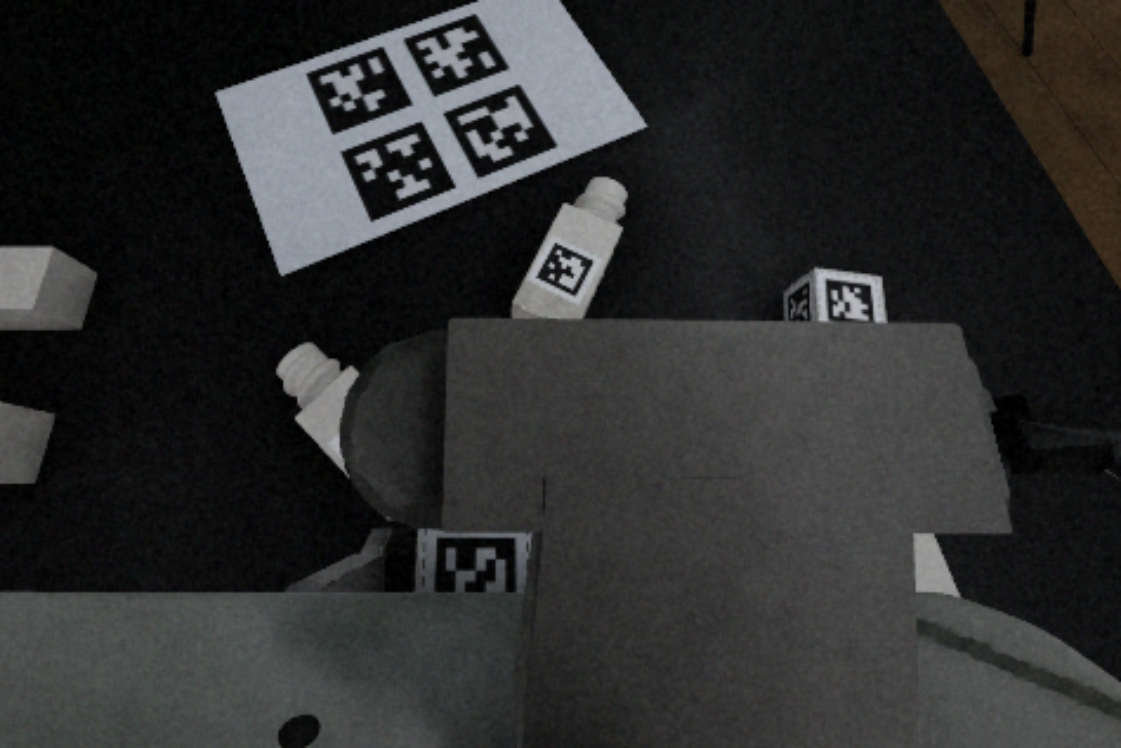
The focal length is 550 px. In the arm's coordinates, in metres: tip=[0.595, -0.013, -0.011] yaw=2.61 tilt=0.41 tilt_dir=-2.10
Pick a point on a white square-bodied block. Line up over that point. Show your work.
White square-bodied block: at (581, 232)
Where the gripper would land: (486, 540)
Offset right in the picture: about 0.044 m
Offset up in the picture: about 0.129 m
Picture right, in the arm's axes = (cos(yaw), sin(yaw)) = (cos(2.61), sin(2.61)) = (-0.862, 0.507)
Picture up, in the arm's axes = (-sin(yaw), cos(yaw)) = (-0.507, -0.862)
Move = offset right * picture right + offset up * picture up = 0.044 * (-0.862, 0.507) + 0.129 * (-0.507, -0.862) = (-0.103, -0.089) m
Target = tip + move = (0.595, -0.013) + (-0.103, -0.089) = (0.492, -0.102) m
Length of the move = sqrt((-0.103)^2 + (-0.089)^2) = 0.136 m
Lined up to begin with (within 0.02 m)? 0.136 >= 0.02, so no
